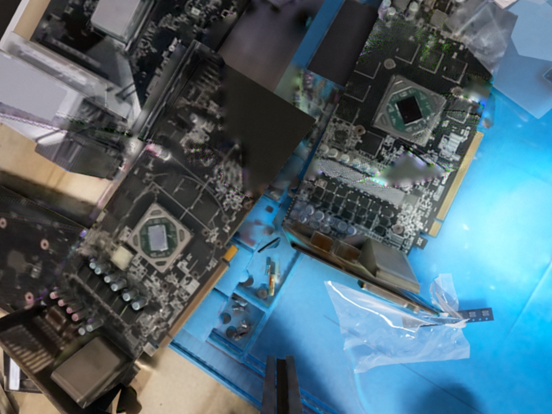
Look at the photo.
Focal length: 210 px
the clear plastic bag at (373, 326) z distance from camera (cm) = 15.6
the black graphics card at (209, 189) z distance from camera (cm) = 15.4
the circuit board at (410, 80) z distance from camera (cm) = 15.1
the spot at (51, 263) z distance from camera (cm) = 17.7
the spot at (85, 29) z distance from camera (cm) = 18.7
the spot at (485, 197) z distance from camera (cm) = 15.3
